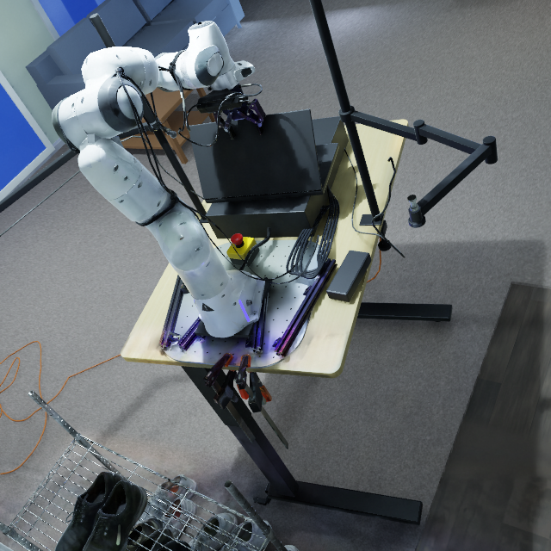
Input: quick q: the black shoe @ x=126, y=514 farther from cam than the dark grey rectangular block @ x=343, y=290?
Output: yes
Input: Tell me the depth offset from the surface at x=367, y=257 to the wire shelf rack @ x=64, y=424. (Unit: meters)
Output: 0.5 m
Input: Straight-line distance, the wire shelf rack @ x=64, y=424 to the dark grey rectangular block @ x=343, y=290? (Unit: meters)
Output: 1.2 m
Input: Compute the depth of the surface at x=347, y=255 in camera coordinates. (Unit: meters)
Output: 1.7 m
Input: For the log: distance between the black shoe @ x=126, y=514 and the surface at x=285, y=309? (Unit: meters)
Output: 0.9 m
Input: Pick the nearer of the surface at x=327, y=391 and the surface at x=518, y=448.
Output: the surface at x=518, y=448
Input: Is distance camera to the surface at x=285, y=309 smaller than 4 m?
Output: yes
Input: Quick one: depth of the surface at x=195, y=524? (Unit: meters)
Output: 2.5 m
